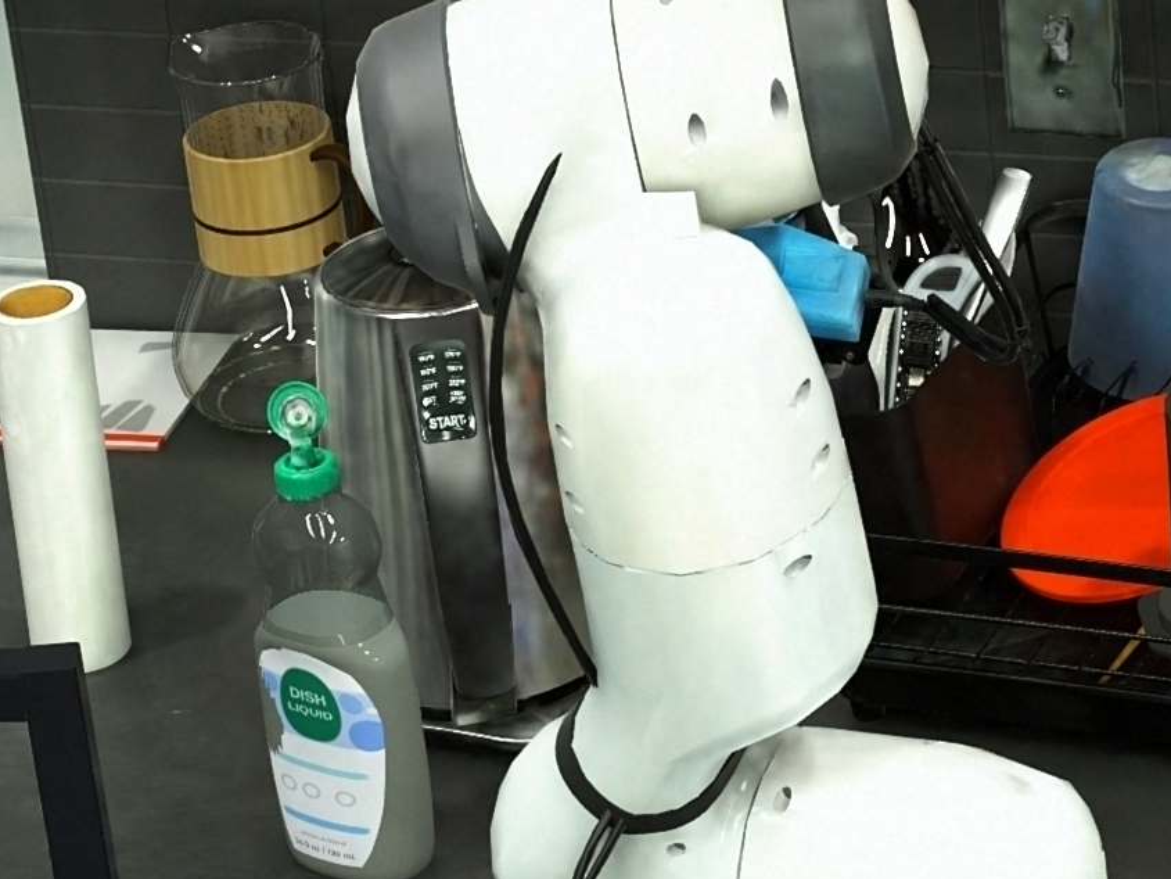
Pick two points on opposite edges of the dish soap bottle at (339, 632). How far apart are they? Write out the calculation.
Real span ≈ 7.4 cm
Edges: (253, 645), (398, 624)
Apparent span = √((398 − 253)² + (645 − 624)²) = 147 px
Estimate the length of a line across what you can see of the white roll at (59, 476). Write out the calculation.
Real span ≈ 5.2 cm
Edges: (8, 483), (107, 470)
Apparent span = √((107 − 8)² + (483 − 470)²) = 100 px
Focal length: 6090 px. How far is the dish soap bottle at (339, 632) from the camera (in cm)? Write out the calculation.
Depth = focal length × real span ÷ apparent span = 6090 × 7.4 ÷ 147 = 306.6 cm
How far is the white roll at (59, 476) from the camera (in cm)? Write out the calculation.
Depth = focal length × real span ÷ apparent span = 6090 × 5.2 ÷ 100 = 316.7 cm
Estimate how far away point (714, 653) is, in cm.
230.2
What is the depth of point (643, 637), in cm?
230.9
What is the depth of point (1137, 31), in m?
3.257
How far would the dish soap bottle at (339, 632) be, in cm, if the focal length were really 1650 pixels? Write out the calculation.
Depth = focal length × real span ÷ apparent span = 1650 × 7.4 ÷ 147 = 83.1 cm
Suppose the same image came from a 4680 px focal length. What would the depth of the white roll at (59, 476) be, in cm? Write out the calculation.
Depth = focal length × real span ÷ apparent span = 4680 × 5.2 ÷ 100 = 243.4 cm
